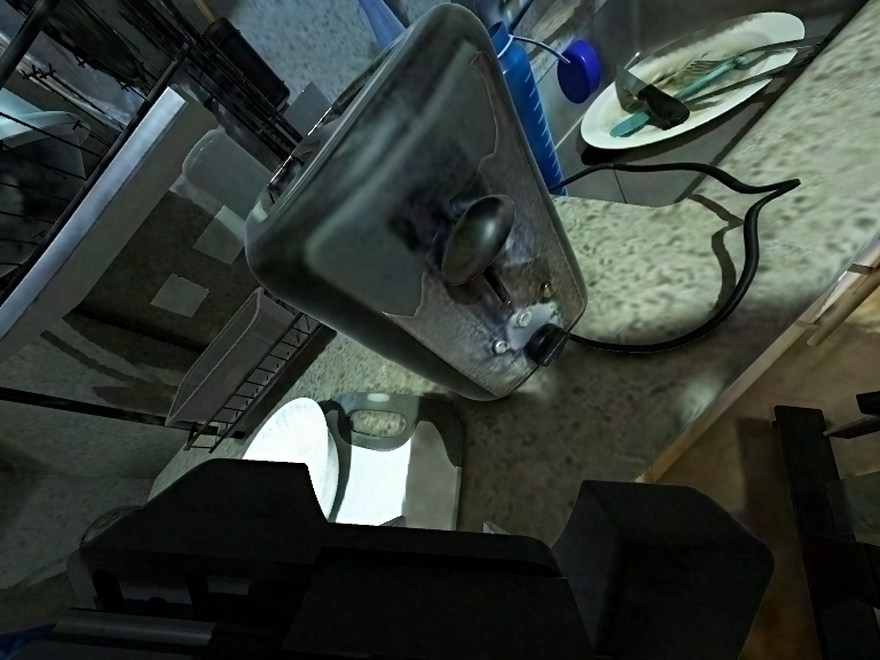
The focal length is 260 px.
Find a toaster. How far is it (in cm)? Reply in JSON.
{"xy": [494, 273], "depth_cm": 12.7}
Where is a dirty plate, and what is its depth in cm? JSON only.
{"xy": [733, 39], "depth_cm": 42.1}
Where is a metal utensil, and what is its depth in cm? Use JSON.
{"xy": [780, 70], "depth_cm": 33.6}
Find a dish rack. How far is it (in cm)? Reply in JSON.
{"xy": [160, 144], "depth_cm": 25.6}
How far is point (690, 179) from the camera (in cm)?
37.8
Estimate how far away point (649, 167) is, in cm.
21.6
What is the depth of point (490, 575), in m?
0.030
